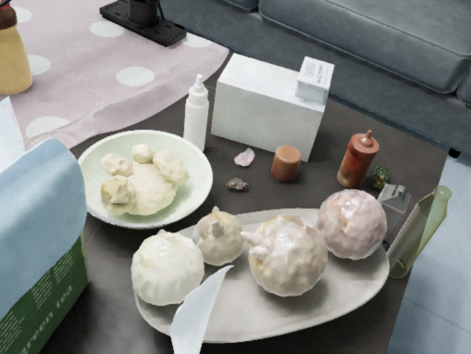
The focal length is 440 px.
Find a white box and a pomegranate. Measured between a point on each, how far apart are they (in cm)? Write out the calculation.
White box: pixel (256, 94), depth ≈ 73.0 cm
Pomegranate: pixel (351, 211), depth ≈ 54.2 cm
Offset in the image plane ≈ 21.4 cm
Depth offset = 73.0 − 54.2 = 18.8 cm
Straight-line distance = √(offset in the image plane² + depth offset²) = √(21.4² + 18.8²) = 28.5 cm
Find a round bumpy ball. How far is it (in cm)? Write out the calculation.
Pixel: (296, 241)
Edges: (270, 218), (305, 291)
Size in the image = √((305 − 270)² + (291 − 218)²) = 81 px
True size ≈ 9.2 cm
Depth = focal length × true size ÷ size in the image = 440 × 9.2 ÷ 81 = 50.0 cm
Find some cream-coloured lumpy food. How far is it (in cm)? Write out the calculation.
Pixel: (129, 191)
Edges: (106, 179), (187, 179)
Size in the image = 187 − 106 = 81 px
True size ≈ 10.9 cm
Depth = focal length × true size ÷ size in the image = 440 × 10.9 ÷ 81 = 59.2 cm
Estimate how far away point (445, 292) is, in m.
1.19
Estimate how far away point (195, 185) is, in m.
0.67
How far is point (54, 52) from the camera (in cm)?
88.3
